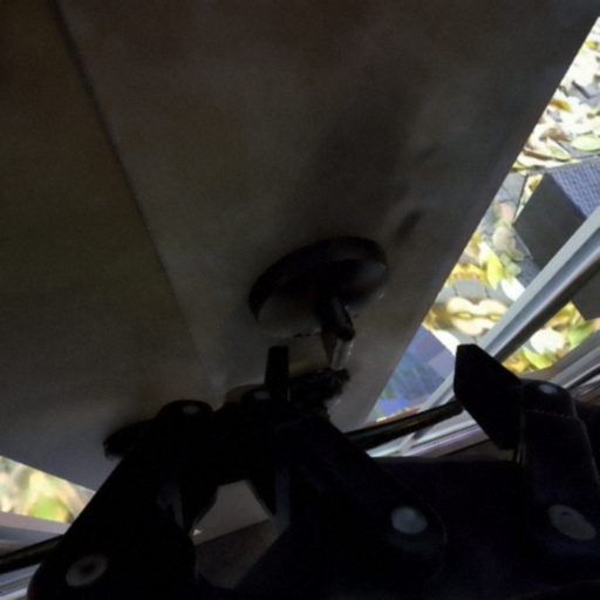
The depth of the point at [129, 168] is 0.12 metres.
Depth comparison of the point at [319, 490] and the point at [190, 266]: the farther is the point at [190, 266].
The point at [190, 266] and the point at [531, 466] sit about 0.12 metres from each other.
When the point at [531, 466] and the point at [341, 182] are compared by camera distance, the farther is the point at [341, 182].
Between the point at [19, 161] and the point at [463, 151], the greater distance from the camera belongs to the point at [463, 151].
